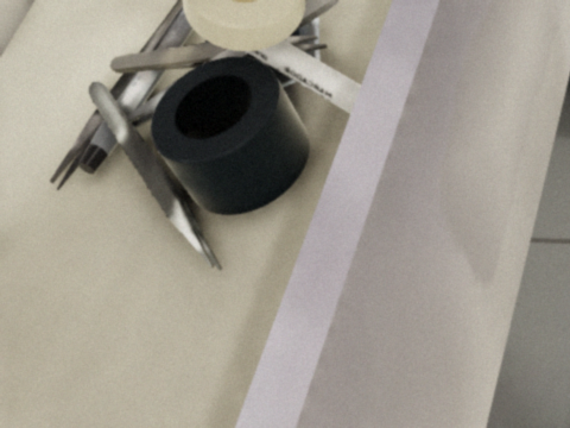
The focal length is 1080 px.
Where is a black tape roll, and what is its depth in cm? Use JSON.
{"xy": [235, 155], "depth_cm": 40.2}
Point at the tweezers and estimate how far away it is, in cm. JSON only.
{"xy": [153, 167], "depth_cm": 44.1}
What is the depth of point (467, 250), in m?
0.352
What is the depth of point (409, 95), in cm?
29.5
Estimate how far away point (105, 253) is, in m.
0.439
